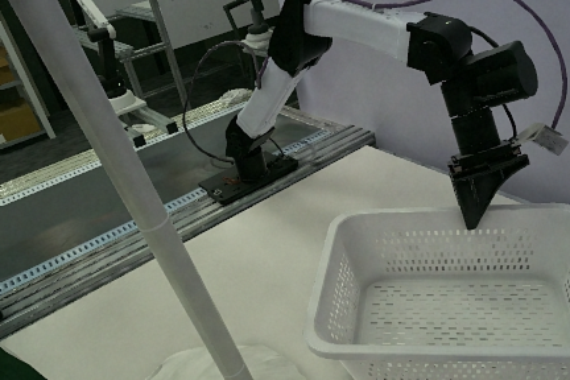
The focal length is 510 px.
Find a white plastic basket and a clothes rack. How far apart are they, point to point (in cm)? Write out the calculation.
White plastic basket: at (354, 231), depth ≈ 75.6 cm
Clothes rack: at (63, 44), depth ≈ 27.6 cm
Gap across the image ≈ 22.2 cm
Depth gap = 75.6 − 27.6 = 48.0 cm
Distance = √(gap across the image² + depth gap²) = √(22.2² + 48.0²) = 52.9 cm
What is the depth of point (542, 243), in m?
0.719
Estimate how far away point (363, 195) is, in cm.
99.6
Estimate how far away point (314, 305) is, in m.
0.605
